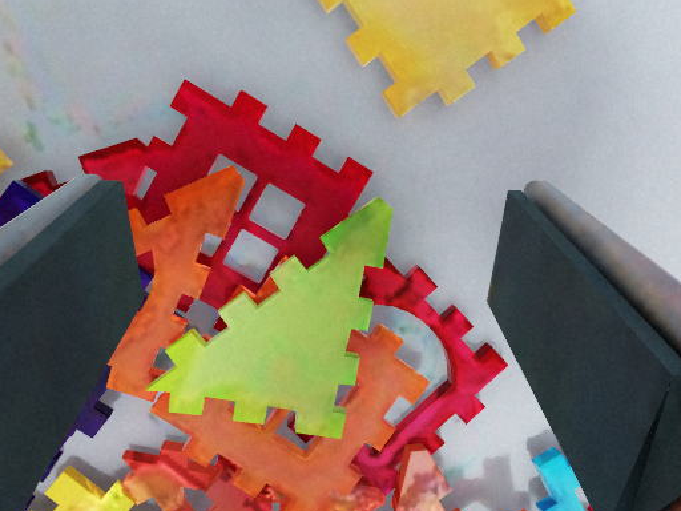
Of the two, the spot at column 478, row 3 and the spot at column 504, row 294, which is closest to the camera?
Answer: Closer: the spot at column 504, row 294
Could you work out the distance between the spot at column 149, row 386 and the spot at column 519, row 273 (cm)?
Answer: My estimate is 8.1 cm.
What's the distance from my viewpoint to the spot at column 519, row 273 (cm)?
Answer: Estimated at 7.3 cm.
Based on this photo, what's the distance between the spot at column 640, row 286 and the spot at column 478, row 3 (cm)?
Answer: Straight line: 8.8 cm.
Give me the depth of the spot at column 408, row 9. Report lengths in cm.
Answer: Around 11.4 cm.
